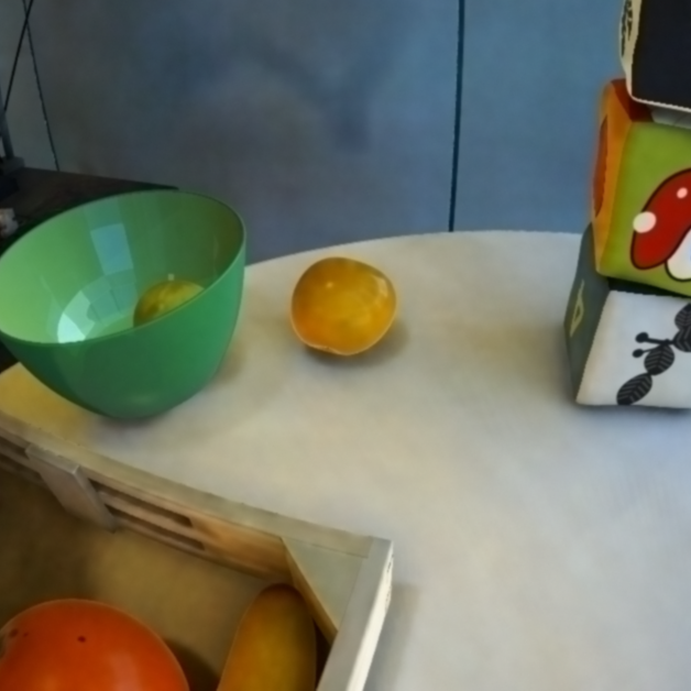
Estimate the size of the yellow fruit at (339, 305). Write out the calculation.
Physical size: about 5.8 cm
Edge pixels: (293, 290), (391, 322)
Apparent size = sqrt((391 - 293)^2 + (322 - 290)^2) = 103 px
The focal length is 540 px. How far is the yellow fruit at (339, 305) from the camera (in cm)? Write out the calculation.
Distance from the camera = focal length * physical size / apparent size = 540 * 5.8 / 103 = 30.4 cm
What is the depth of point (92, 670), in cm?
10.9
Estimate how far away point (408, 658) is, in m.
0.17
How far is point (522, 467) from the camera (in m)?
0.25
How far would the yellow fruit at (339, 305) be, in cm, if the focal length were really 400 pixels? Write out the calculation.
Distance from the camera = focal length * physical size / apparent size = 400 * 5.8 / 103 = 22.5 cm
